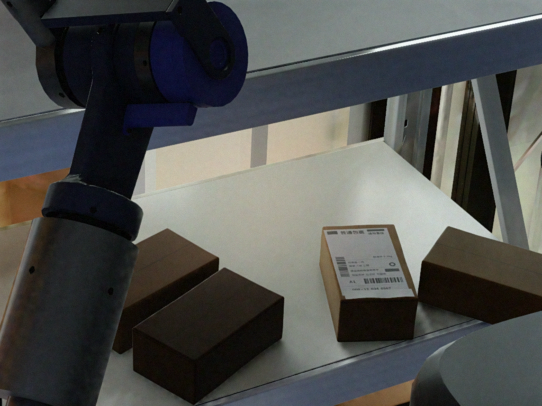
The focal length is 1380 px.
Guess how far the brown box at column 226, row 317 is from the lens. From where the picture was taken, the brown box at column 226, row 317 is about 1.43 m away.
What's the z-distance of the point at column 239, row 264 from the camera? The distance between the lens and the point at column 239, row 264 is 1.61 m.
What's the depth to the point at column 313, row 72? The estimated depth of the point at column 313, row 72 from the camera is 1.24 m.
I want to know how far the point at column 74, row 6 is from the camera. The depth at the point at column 74, row 6 is 0.98 m.
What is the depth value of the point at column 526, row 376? The picture puts the point at column 526, row 376 at a depth of 0.89 m.
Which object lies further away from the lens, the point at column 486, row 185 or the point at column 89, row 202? Seen from the camera, of the point at column 486, row 185 and the point at column 89, row 202 the further one is the point at column 486, row 185.
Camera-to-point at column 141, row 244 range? The distance between the lens and the point at column 141, row 244 is 1.53 m.
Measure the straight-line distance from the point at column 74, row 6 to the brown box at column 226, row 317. The distance separating the point at column 74, row 6 and the brown box at column 226, row 317 is roughly 0.52 m.
